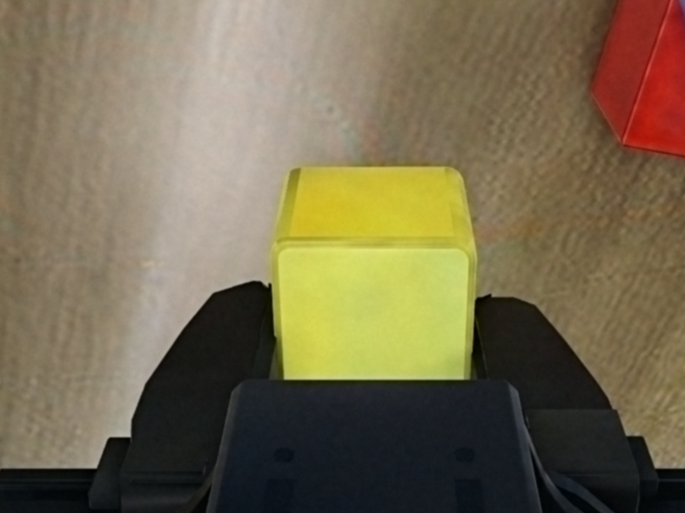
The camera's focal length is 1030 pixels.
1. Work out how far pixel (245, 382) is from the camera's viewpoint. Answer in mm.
103 mm
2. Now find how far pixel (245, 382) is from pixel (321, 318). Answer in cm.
5 cm
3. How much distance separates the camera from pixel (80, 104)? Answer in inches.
9 in
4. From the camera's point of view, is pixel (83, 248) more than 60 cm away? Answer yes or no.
No
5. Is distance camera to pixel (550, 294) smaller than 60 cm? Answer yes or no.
Yes
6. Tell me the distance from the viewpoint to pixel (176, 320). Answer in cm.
25 cm
